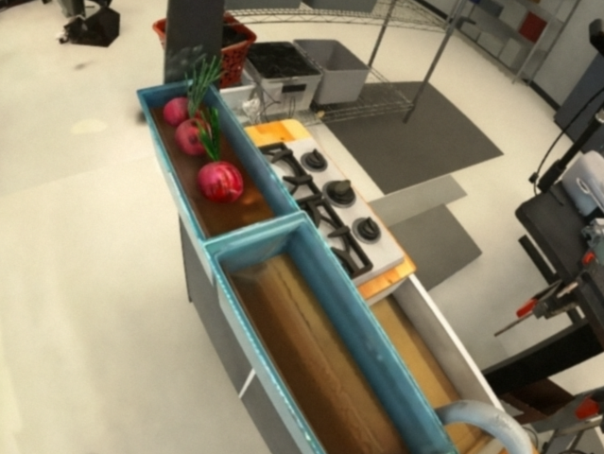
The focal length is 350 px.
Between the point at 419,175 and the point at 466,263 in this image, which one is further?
the point at 419,175

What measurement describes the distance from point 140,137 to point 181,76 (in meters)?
1.10

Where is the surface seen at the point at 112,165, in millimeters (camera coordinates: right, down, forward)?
(-766, -255, 1245)

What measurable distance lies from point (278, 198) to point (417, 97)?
1.68 metres

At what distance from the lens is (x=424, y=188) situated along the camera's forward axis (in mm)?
1577

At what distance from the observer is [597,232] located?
46.5cm

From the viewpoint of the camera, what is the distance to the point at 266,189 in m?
0.36

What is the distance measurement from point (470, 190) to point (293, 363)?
1687 millimetres

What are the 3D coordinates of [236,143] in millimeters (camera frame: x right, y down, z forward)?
(-76, -98, 393)

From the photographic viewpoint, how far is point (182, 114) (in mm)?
394

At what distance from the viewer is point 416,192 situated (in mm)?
1544

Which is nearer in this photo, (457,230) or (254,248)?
(254,248)

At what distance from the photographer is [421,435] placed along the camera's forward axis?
249mm

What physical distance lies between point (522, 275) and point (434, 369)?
121.3 cm

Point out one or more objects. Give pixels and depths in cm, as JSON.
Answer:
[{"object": "faucet spout", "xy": [483, 414], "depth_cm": 21.3}, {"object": "toy radish", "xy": [213, 175], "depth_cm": 33.6}, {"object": "red radish", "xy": [193, 141], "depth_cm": 36.7}, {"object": "teal planter box", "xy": [350, 415], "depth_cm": 26.7}, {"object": "stove knob", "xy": [335, 192], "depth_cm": 55.3}]

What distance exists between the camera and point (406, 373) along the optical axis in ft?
0.85

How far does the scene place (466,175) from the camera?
1.75m

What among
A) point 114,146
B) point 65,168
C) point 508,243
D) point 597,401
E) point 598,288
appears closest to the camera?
point 598,288
